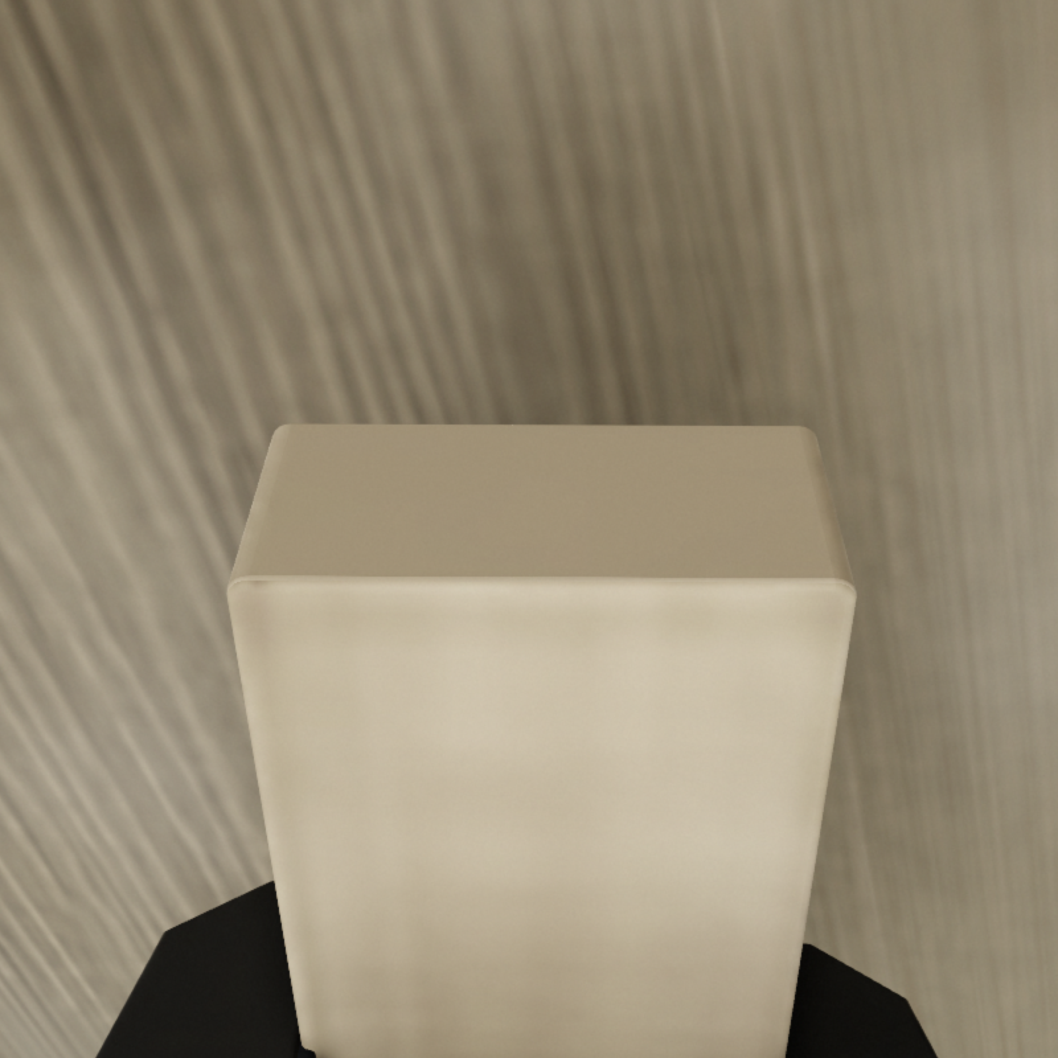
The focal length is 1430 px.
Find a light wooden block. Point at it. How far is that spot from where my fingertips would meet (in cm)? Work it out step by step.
Where the fingertips would meet: pixel (546, 1022), depth: about 10.6 cm
Light wooden block: pixel (623, 794), depth: about 7.4 cm
Forward = object depth - fingertip depth = 7.4 - 10.6 = -3.2 cm
Right of the fingertips: about 0.4 cm
Down from the fingertips: about -2.6 cm
Straight-line distance = sqrt(forward^2 + right^2 + down^2) = sqrt((-3.2)^2 + 0.4^2 + (-2.6)^2) = 4.1 cm
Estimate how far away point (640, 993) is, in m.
0.083
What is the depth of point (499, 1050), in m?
0.087
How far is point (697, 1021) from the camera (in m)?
0.085
